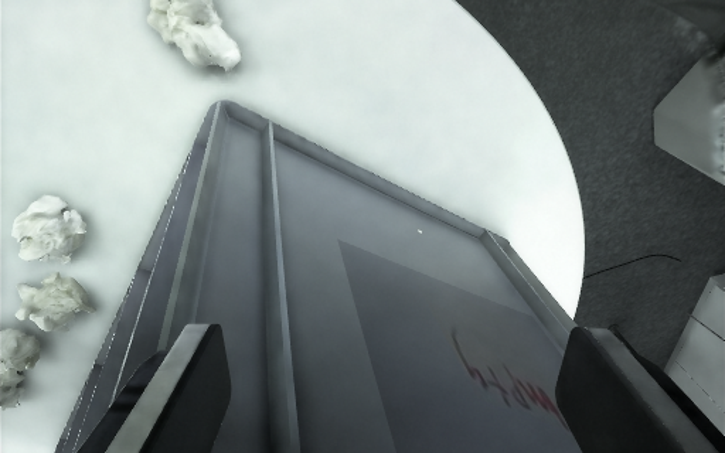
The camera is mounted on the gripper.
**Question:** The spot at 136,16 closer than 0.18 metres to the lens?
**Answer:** No.

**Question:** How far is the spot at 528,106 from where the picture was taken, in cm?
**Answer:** I'd say 45.8 centimetres.

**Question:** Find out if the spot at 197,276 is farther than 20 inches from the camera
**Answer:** No.

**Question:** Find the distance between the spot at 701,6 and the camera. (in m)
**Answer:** About 1.178 metres from the camera.

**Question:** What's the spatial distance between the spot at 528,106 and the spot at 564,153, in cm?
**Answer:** Around 8.3 centimetres, point to point.

